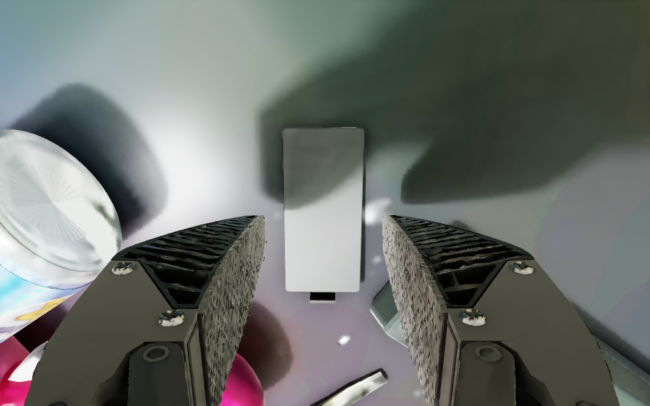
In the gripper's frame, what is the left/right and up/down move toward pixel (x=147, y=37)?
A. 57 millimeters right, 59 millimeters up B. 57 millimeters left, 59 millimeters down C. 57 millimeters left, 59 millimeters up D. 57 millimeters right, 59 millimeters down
C
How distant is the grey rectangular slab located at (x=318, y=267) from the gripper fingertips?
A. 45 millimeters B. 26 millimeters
B
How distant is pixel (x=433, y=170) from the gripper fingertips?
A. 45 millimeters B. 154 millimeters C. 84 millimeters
A
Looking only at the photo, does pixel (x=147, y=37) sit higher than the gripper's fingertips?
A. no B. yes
B
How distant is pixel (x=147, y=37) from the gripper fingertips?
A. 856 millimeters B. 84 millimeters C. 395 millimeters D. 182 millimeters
B
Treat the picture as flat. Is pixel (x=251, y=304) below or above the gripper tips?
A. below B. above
A
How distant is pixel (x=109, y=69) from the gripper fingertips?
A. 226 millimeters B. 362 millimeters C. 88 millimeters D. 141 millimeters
C
